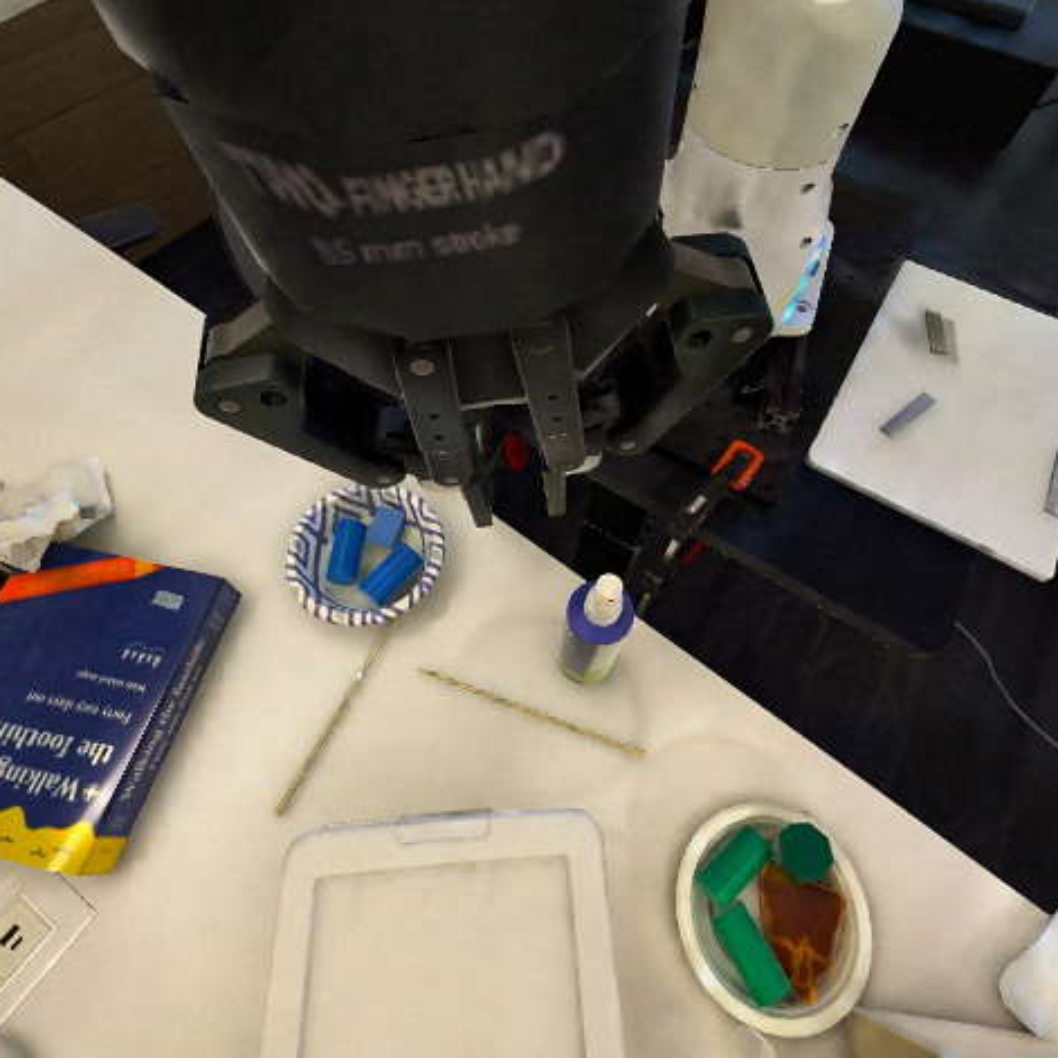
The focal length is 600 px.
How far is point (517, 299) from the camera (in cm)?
8.7
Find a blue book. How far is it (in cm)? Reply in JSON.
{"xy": [95, 701], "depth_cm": 49.2}
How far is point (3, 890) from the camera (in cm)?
46.5
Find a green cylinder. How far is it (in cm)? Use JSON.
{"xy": [762, 969], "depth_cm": 43.6}
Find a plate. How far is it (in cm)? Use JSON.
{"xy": [769, 1018], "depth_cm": 43.5}
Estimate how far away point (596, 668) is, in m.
0.504
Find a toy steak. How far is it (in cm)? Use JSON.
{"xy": [821, 910], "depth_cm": 46.8}
